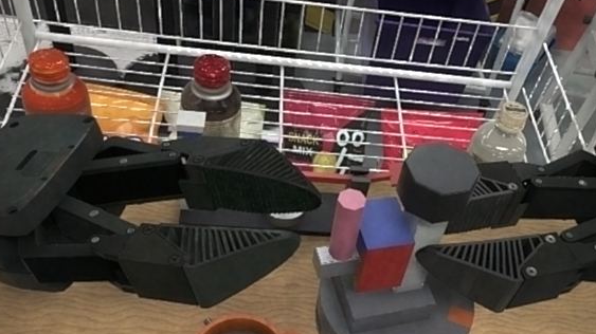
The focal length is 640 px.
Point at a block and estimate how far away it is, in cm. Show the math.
Location: (375, 237)
Opposite edges: (377, 289), (393, 196)
Apparent size = √((393 − 377)² + (289 − 196)²) = 94 px
Real size ≈ 4.7 cm
Distance from the camera = focal length × real size / apparent size = 640 × 4.7 / 94 = 32.0 cm
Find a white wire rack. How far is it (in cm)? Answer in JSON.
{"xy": [549, 10], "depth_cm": 83.6}
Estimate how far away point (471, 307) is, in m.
0.359
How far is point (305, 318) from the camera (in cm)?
56.5
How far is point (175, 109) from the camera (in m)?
0.953
